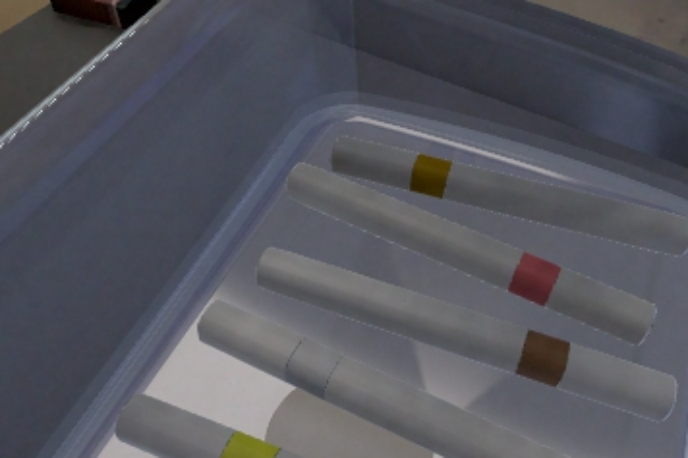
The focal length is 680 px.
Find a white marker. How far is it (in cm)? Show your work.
Position in the image: (630, 327)
Edges: (384, 216), (651, 327)
Size in pixels = sqrt((651 - 384)^2 + (327 - 216)^2) = 289 px
Real size: about 8.6 cm
Depth = focal length * real size / size in pixels = 680 * 8.6 / 289 = 20.2 cm
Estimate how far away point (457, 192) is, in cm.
23.3
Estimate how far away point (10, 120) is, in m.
0.281
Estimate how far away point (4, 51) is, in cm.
31.0
